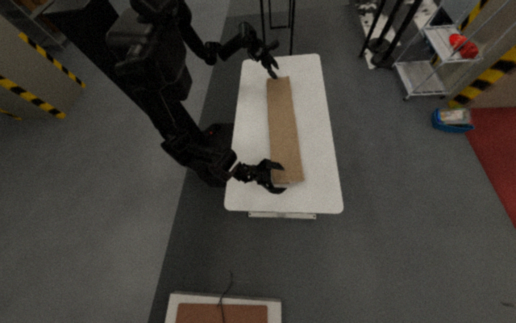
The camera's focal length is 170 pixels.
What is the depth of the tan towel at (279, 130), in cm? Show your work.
True size ≈ 16.8 cm
Edges: (269, 132), (296, 128)
Size in the image = √((296 - 269)² + (132 - 128)²) = 27 px
Depth = focal length · true size / size in the image = 170 · 16.8 / 27 = 105.8 cm
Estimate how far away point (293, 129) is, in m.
1.051
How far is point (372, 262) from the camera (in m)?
1.374
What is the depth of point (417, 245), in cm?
139.0
